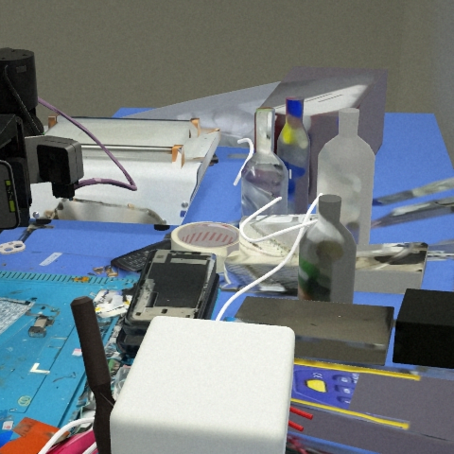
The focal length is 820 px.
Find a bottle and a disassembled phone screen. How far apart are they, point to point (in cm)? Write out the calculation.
Bottle: at (324, 237), depth ≈ 85.7 cm
Disassembled phone screen: at (165, 272), depth ≈ 88.8 cm
Gap in the image plane ≈ 16.9 cm
Depth gap = 88.8 - 85.7 = 3.1 cm
Distance = sqrt(gap in the image plane^2 + depth gap^2) = sqrt(16.9^2 + 3.1^2) = 17.2 cm
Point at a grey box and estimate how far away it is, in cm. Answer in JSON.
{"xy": [333, 336], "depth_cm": 80.1}
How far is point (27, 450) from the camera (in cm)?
65.7
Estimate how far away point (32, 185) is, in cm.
111.3
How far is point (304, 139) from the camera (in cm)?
109.5
